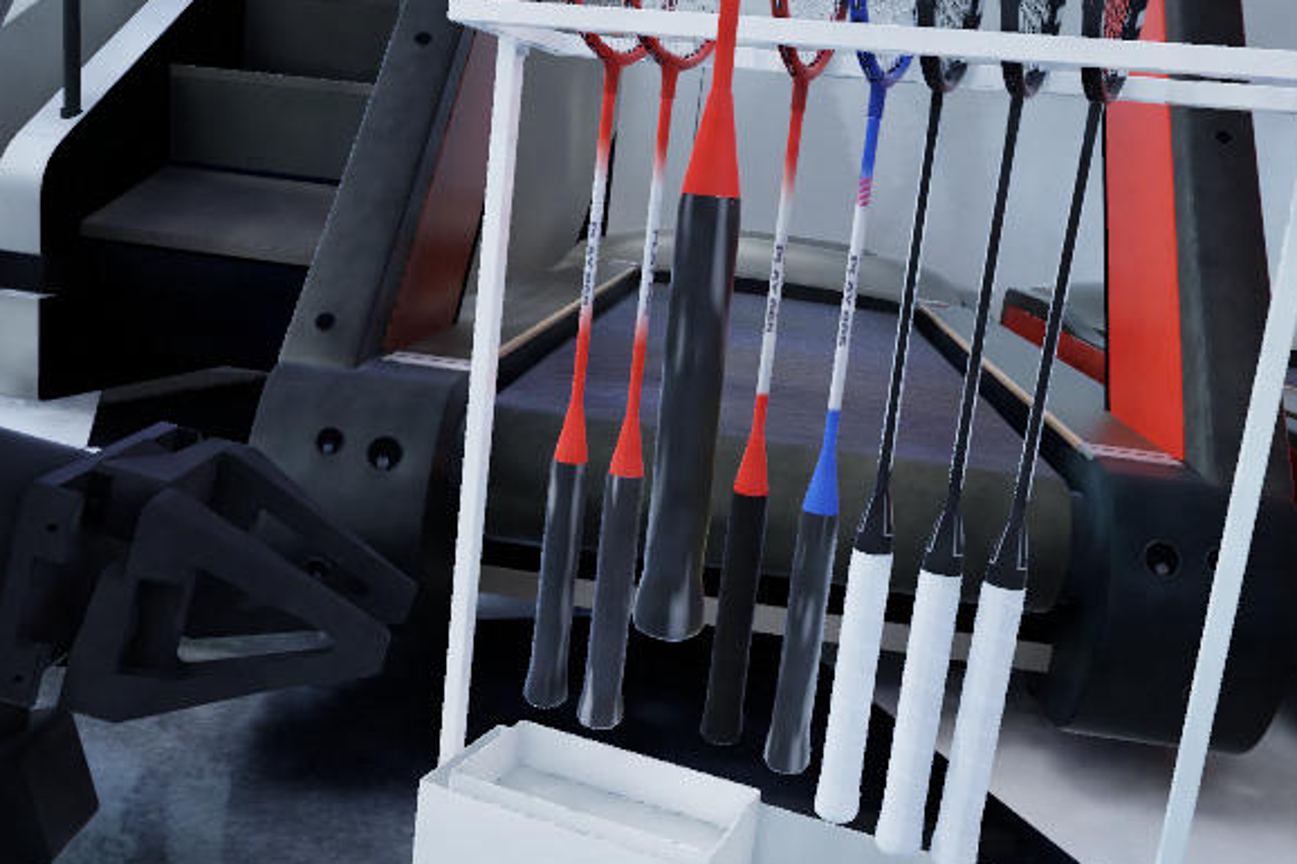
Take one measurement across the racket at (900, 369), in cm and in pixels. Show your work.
Physical size ~ 44.1 cm
Edge pixels: (836, 823), (944, 62)
Size in pixels = sqrt((944 - 836)**2 + (823 - 62)**2) = 769 px
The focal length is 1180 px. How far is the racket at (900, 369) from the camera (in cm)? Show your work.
Distance = focal length * physical size / size in pixels = 1180 * 44.1 / 769 = 67.7 cm
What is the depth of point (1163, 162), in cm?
129.9
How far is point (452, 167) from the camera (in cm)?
130.9
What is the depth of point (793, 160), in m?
0.680
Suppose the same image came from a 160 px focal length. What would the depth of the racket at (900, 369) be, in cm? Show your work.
Distance = focal length * physical size / size in pixels = 160 * 44.1 / 769 = 9.2 cm
